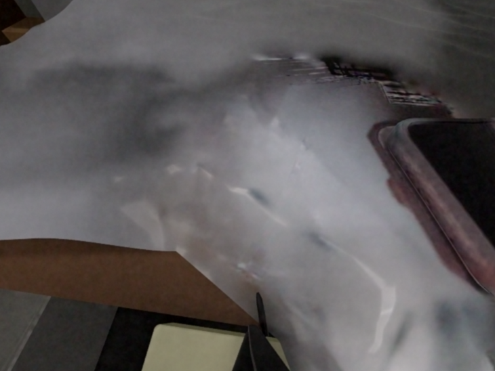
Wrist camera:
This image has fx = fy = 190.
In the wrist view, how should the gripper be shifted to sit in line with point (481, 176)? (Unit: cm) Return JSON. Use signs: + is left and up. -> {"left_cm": -9.3, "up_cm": 6.2}
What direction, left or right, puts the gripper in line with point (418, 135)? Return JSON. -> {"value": "right"}
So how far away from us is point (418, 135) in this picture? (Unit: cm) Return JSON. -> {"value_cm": 8.7}
